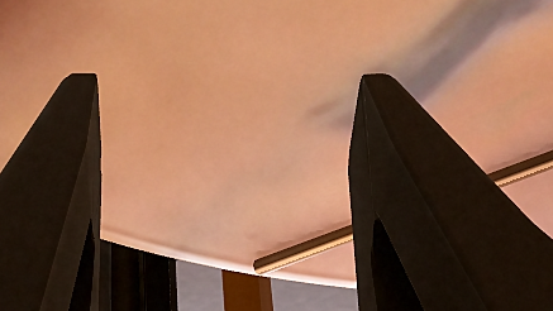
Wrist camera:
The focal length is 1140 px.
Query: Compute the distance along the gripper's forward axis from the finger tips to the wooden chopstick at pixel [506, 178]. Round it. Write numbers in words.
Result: Fifteen centimetres
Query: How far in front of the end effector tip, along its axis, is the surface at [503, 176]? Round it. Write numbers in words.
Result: Fifteen centimetres
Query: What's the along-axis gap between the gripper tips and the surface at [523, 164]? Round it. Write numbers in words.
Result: Fifteen centimetres
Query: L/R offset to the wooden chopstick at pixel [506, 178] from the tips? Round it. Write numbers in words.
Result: Ten centimetres right
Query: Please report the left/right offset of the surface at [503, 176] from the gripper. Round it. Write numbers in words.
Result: Ten centimetres right
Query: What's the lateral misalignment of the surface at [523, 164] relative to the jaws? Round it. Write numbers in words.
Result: Ten centimetres right
